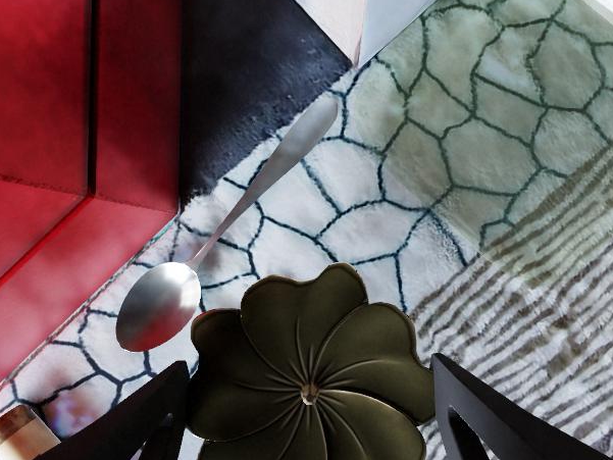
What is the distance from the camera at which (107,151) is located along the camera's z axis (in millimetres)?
87

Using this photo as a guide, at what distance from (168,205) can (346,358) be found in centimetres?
8.6

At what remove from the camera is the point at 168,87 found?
4.88 inches

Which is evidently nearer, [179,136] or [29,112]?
[29,112]

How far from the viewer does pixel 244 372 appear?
0.10 m

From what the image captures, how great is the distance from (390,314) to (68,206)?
0.09 metres

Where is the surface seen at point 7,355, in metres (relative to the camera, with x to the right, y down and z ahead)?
(-0.108, 0.046, 0.117)

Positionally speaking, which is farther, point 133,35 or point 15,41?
point 133,35

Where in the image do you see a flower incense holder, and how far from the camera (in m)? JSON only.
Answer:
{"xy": [296, 359], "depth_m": 0.106}

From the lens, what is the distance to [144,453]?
0.09m

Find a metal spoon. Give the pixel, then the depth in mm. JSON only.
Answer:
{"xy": [157, 307], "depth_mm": 132}

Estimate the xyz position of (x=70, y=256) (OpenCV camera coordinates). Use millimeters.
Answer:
(-70, 8, 96)

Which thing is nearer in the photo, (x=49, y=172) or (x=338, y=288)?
(x=49, y=172)

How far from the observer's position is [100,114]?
8.4 cm

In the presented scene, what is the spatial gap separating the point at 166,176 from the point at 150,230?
22mm

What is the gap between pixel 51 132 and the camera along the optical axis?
68mm

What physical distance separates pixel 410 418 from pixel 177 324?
0.299ft

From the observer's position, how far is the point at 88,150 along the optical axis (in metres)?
0.08

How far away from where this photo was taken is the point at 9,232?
6.9 centimetres
